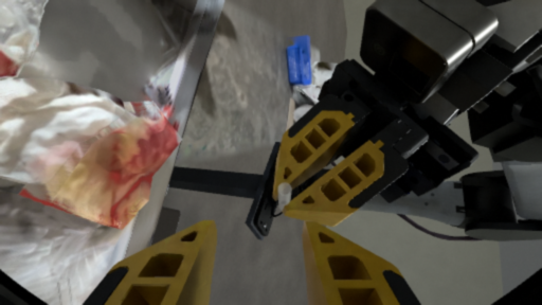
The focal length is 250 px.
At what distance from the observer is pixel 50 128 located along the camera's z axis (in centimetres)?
16.9

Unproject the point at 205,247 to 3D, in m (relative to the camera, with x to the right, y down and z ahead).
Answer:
(-0.025, 0.036, 0.096)

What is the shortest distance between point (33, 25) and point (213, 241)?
196 mm

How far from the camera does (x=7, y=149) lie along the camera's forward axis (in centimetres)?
15.2

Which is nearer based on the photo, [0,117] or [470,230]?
[0,117]

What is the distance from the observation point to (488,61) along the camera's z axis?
9.5 cm

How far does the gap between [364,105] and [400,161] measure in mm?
40

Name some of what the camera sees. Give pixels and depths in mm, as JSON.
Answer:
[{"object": "white cloth", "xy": [49, 125], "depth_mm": 168}]

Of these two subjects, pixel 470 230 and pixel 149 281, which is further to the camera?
pixel 470 230

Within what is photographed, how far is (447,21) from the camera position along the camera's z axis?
92mm

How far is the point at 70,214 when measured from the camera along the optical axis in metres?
0.198

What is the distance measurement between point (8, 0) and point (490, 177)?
1.861ft

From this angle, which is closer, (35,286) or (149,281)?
(149,281)

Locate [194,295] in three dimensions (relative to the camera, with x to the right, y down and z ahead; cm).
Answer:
(-2.5, 4.7, 8.4)

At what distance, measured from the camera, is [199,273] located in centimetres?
8.9

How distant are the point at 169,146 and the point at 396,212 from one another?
39.8 centimetres

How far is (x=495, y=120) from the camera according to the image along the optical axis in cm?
19.6

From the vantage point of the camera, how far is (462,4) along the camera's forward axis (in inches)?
3.60
